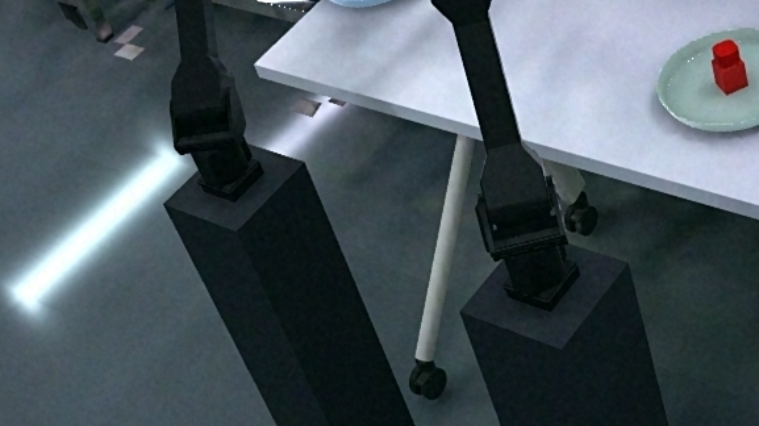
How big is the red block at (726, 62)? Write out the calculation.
True size ≈ 6.5 cm
Edges: (719, 42), (736, 91)
Size in pixels = √((736 - 719)² + (91 - 42)²) = 52 px
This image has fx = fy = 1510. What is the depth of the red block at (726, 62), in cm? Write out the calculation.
Distance = focal length · true size / size in pixels = 1510 · 6.5 / 52 = 188.8 cm
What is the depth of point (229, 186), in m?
1.97
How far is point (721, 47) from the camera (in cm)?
181.2
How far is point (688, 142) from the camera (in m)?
1.80
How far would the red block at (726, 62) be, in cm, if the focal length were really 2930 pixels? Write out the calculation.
Distance = focal length · true size / size in pixels = 2930 · 6.5 / 52 = 366.2 cm
